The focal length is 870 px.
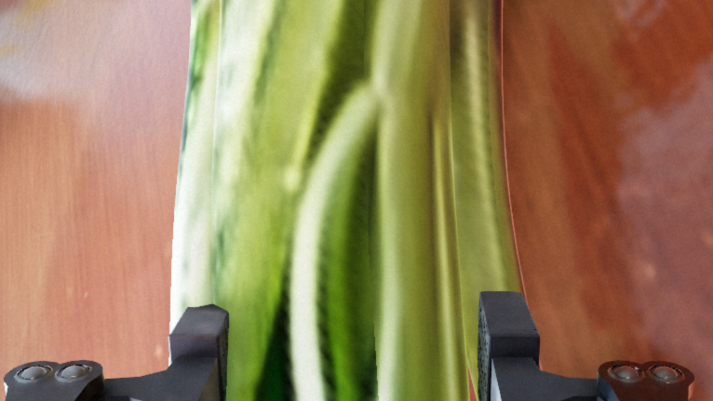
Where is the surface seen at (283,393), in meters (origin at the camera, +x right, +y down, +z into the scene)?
(-0.011, 0.029, 0.130)

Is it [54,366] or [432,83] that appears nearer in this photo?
[54,366]

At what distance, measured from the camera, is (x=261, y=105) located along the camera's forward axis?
146 mm

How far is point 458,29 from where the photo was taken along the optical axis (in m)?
0.17

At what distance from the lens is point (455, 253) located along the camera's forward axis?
15.4 cm

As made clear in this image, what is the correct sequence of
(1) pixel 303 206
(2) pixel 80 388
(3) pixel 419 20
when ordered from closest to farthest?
1. (2) pixel 80 388
2. (1) pixel 303 206
3. (3) pixel 419 20

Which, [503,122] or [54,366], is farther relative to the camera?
[503,122]

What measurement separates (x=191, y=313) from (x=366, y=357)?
0.03 meters

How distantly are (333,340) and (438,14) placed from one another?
0.07 meters

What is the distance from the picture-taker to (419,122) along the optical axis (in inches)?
5.98

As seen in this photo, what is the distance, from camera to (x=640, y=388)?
11.3 centimetres

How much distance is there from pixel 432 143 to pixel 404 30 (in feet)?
0.07

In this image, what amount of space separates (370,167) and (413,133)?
13 millimetres

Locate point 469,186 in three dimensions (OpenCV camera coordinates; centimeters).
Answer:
(2.1, -0.3, 16.1)

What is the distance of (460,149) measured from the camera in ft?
0.54

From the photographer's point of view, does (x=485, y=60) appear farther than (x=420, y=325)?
Yes

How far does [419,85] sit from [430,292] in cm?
3.8

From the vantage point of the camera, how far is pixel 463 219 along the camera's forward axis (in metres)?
0.16

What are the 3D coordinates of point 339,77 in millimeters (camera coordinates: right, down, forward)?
(-3, -20, 145)

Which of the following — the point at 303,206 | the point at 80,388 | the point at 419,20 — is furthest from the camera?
the point at 419,20

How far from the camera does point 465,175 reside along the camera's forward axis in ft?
0.53

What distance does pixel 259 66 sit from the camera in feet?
0.49
